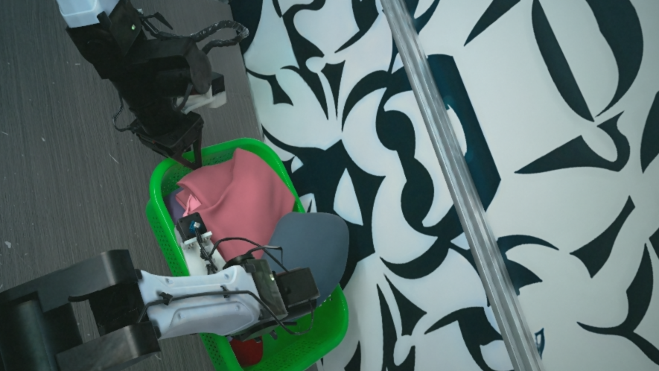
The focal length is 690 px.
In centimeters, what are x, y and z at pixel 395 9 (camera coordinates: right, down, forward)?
(11.2, -30.1, 118.5)

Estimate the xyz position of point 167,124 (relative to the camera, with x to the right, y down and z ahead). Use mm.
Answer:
(-226, -85, 962)

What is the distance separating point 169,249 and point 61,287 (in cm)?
47.8

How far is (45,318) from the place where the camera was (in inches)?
21.98

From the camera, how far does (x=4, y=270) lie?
0.963 m

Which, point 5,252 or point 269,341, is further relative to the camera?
point 269,341

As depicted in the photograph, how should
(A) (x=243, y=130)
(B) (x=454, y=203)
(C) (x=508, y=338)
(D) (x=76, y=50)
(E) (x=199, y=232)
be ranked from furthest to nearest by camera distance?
(A) (x=243, y=130) → (D) (x=76, y=50) → (B) (x=454, y=203) → (C) (x=508, y=338) → (E) (x=199, y=232)

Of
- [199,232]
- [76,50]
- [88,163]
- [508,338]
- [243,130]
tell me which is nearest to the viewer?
[199,232]

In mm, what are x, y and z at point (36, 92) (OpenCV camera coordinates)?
(-479, -152, 1128)

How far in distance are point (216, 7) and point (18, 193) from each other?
0.668 metres

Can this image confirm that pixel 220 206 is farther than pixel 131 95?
Yes

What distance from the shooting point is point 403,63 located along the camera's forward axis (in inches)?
45.75

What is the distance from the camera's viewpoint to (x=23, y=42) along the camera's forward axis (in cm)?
115.6

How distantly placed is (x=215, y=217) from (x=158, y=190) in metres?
0.091

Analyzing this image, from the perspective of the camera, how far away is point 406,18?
1.193 metres

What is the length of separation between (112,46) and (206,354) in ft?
1.696

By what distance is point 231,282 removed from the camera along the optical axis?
699 mm

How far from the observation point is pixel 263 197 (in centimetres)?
105.3

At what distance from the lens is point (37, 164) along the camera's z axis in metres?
1.070

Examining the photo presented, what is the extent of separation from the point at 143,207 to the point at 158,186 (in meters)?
0.183

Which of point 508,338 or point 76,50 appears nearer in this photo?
point 508,338

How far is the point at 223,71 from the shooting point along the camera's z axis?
1.442 metres

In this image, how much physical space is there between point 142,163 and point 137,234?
0.138m
